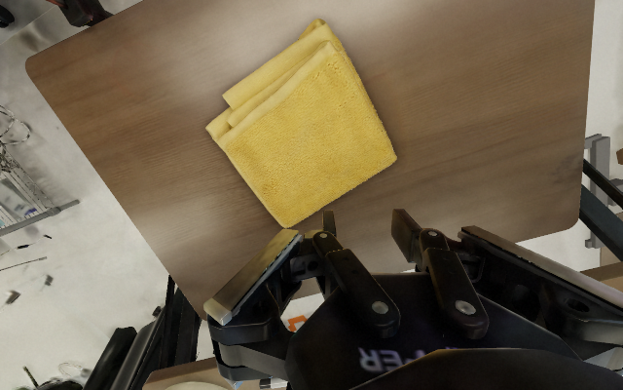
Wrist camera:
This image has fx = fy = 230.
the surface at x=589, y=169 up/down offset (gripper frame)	up 0.9 cm
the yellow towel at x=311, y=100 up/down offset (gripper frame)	up 9.1 cm
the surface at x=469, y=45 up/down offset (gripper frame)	up 14.9 cm
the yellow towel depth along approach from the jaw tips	12.5 cm
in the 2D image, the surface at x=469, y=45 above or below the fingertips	above
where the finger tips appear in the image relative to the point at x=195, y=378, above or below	above
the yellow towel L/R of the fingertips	left
